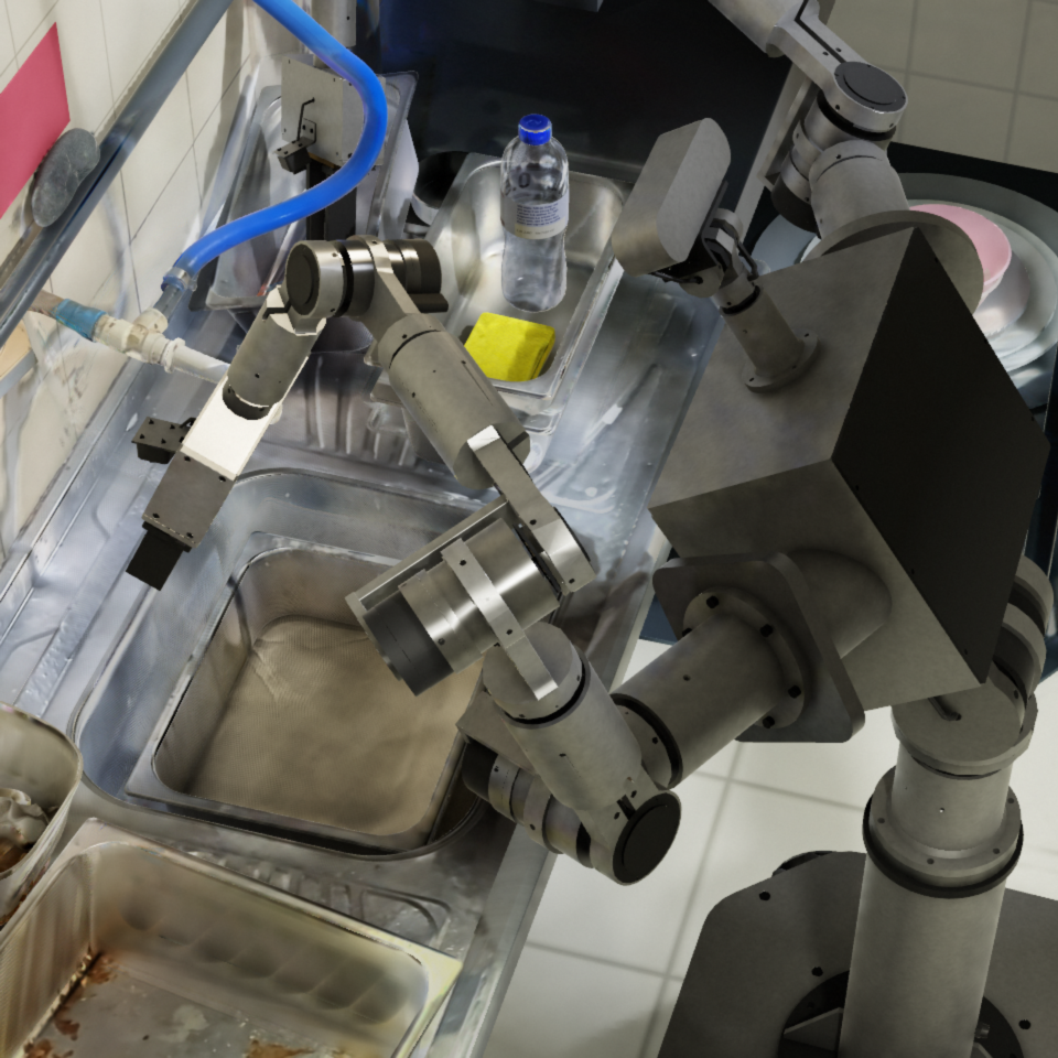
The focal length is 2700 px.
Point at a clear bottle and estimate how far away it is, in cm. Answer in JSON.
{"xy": [520, 196], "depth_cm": 251.3}
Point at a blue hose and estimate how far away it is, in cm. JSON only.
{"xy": [362, 166], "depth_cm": 228.7}
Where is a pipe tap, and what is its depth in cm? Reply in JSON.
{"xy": [146, 333], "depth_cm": 221.3}
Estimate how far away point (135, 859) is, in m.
2.083
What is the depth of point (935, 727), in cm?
224.1
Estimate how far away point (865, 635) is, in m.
2.050
